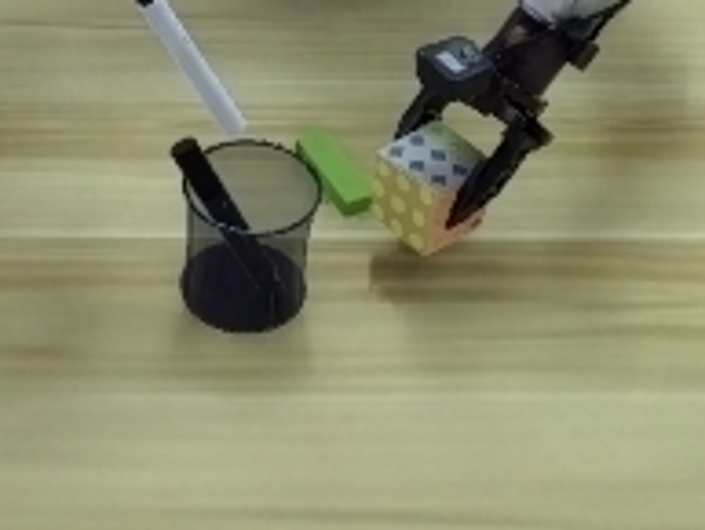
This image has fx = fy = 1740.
Where along the depth axis is the black mesh pen holder at (268, 188), counting from the camera? No need to be exact.
=> 1.13 m
Let me know the depth of pixel (348, 111). No need to be exact.
=> 1.28 m
Is pixel (491, 232) located more distant from the camera compared to the white marker pen at (202, 78)?
=> yes
Next, the distance between the black mesh pen holder at (268, 188) and the white marker pen at (202, 78). No need to be exact.
=> 0.12 m
Say the depth of the multicoloured cube at (407, 180). No need to be exact.
=> 1.11 m
How far does the camera sit from pixel (582, 202)? No need to be exact.
=> 1.24 m
